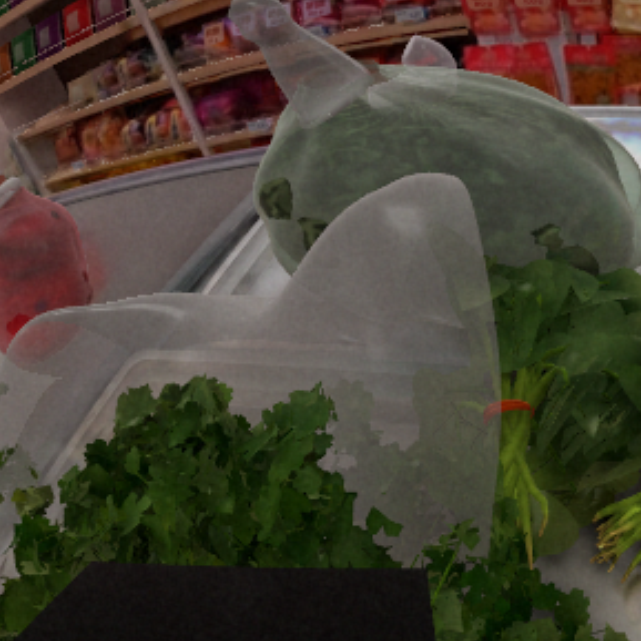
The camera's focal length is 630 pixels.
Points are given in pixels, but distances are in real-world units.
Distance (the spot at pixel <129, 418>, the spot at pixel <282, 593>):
0.29 m
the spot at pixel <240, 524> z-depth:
0.31 m
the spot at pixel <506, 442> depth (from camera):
0.33 m
